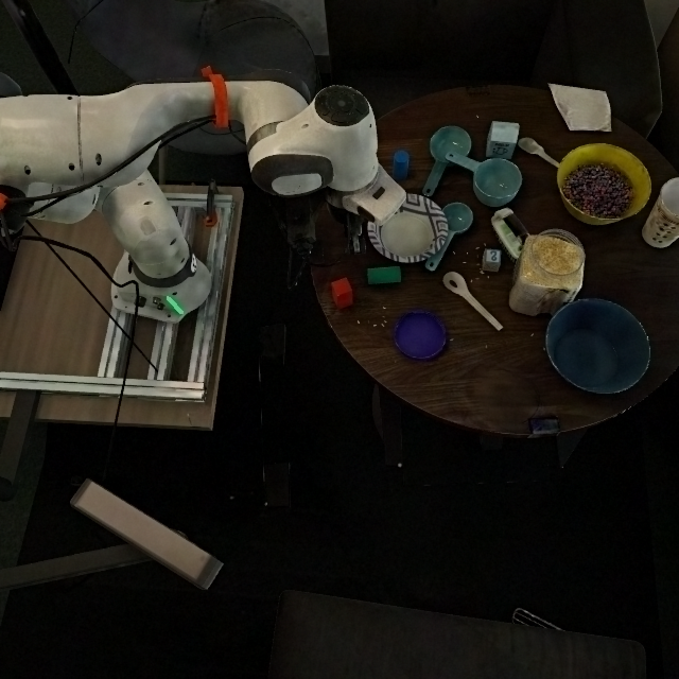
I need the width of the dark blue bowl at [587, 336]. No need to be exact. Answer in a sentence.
I'd put it at 0.2m.

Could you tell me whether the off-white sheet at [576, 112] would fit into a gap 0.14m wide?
Yep.

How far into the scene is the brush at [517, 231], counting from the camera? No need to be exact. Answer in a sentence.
It's about 1.2m away.

